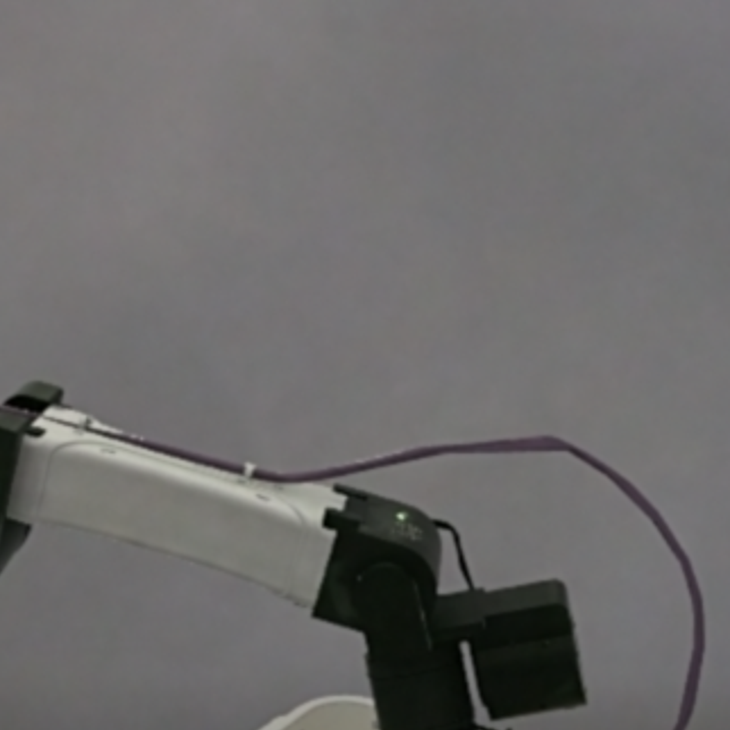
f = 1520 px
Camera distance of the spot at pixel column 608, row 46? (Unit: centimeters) 109.7cm
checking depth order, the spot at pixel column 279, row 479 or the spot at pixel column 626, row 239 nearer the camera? the spot at pixel column 279, row 479
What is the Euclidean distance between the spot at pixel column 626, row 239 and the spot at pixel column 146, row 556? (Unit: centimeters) 44.7cm
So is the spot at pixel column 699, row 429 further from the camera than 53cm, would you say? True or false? true
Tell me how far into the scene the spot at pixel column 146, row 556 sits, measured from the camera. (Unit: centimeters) 119.9cm
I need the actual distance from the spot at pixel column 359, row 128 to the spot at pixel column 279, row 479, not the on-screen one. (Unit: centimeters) 35.9cm
